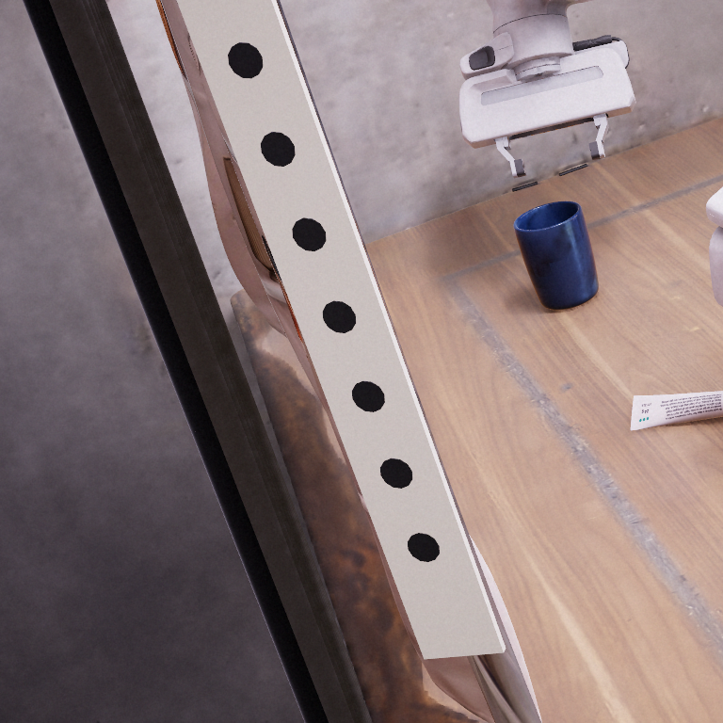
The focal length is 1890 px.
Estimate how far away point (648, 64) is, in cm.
256.2
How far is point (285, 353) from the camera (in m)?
2.29
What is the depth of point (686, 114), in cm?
259.7
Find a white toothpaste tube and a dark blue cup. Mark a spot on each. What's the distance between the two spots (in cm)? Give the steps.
White toothpaste tube: pixel (668, 413), depth ≈ 183.7 cm
Dark blue cup: pixel (559, 227), depth ≈ 211.6 cm
Gap across the image ≈ 22.0 cm
Depth gap = 211.6 − 183.7 = 27.9 cm
Distance = √(gap across the image² + depth gap²) = √(22.0² + 27.9²) = 35.5 cm
